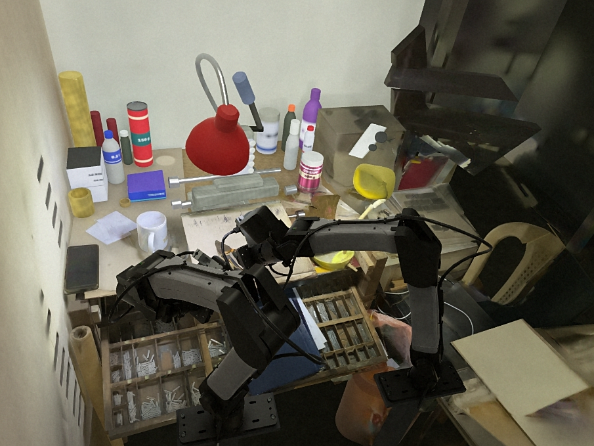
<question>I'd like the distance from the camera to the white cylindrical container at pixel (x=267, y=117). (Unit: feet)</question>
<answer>Estimated at 5.4 ft.</answer>
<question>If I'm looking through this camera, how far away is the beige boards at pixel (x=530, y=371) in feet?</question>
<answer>The depth is 3.9 ft.</answer>
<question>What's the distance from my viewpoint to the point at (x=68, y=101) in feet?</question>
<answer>Roughly 4.3 ft from the viewpoint.</answer>
